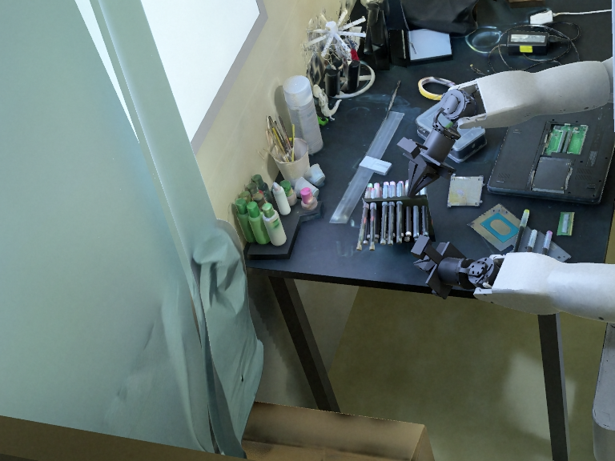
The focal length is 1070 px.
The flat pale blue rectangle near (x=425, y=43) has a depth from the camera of 2.9m.
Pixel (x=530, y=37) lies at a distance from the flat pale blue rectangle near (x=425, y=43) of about 0.3m.
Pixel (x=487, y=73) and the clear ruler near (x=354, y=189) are 0.5m apart.
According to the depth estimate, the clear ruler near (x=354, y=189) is 2.6m from the camera.
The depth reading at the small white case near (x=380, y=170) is 2.6m.
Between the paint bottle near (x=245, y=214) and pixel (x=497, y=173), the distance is 0.6m.
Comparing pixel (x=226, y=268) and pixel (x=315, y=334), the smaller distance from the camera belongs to pixel (x=226, y=268).
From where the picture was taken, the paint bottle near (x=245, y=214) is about 2.4m away.
